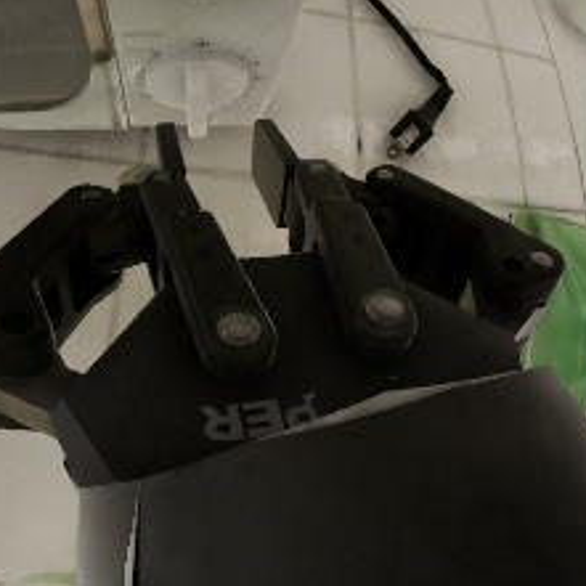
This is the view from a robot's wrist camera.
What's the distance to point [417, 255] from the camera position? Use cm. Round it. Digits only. 14
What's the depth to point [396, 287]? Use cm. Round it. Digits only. 9
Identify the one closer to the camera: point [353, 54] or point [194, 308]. point [194, 308]
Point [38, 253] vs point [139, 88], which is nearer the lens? point [38, 253]
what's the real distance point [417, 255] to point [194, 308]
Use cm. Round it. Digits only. 8
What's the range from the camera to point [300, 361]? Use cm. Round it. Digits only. 8
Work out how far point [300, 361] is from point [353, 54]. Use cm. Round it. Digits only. 24
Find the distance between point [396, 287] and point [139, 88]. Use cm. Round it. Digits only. 14
